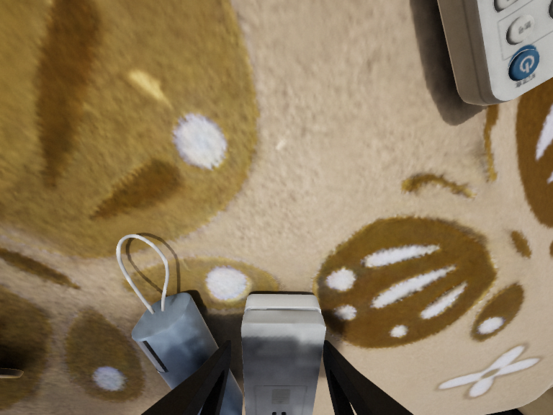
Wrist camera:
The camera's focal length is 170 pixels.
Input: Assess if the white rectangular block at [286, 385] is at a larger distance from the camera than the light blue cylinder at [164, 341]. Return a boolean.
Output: True
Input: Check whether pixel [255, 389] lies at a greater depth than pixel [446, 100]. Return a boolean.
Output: True
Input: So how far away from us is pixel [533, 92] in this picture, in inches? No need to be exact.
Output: 3 inches
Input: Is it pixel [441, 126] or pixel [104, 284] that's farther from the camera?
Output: Pixel [104, 284]
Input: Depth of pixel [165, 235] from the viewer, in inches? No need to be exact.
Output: 4 inches
